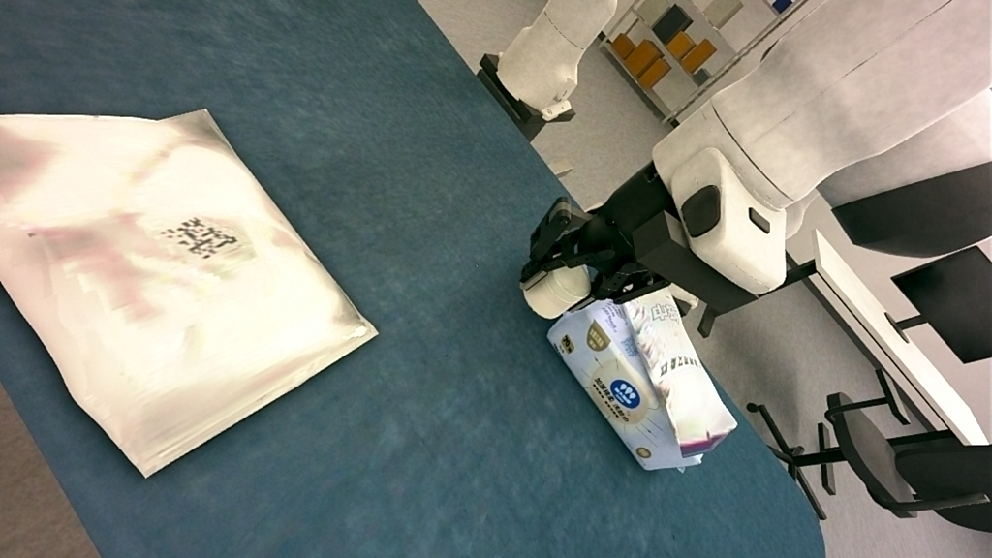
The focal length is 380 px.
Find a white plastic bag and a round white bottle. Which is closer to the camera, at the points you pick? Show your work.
White plastic bag: at (176, 236), depth: about 27.9 cm
Round white bottle: at (547, 309), depth: about 37.8 cm
Compare the depths: 27.9 < 37.8
Closer to the camera: white plastic bag
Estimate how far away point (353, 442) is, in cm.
31.4
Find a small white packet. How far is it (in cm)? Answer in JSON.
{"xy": [702, 426], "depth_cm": 41.7}
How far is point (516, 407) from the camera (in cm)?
42.4
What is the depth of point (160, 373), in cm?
24.6
